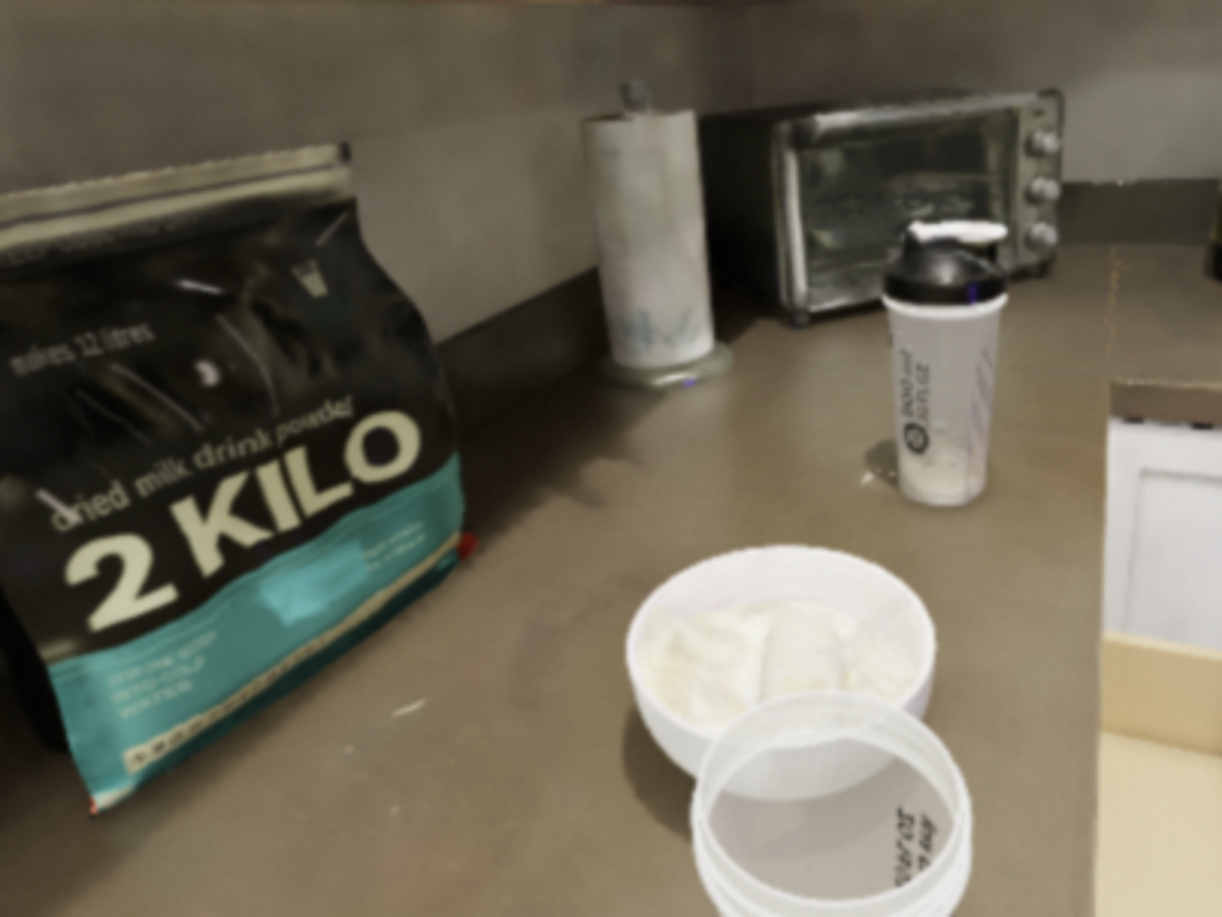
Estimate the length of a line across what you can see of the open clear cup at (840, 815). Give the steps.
Actual span ≈ 9.0 cm
Endpoints: (693, 815), (970, 815)
Apparent span = 970 - 693 = 277 px
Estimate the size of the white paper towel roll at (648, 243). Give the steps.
Actual span ≈ 28.1 cm
Endpoints: (636, 115), (661, 365)
Apparent span = √((661 - 636)² + (365 - 115)²) = 251 px
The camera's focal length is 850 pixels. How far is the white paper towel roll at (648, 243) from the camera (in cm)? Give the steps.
Distance from the camera = focal length × actual span / apparent span = 850 × 28.1 / 251 = 95.2 cm
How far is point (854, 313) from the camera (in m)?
1.204
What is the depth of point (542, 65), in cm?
102.0
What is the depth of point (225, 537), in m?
0.506
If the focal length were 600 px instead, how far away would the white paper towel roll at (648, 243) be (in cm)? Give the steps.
Distance from the camera = focal length × actual span / apparent span = 600 × 28.1 / 251 = 67.2 cm
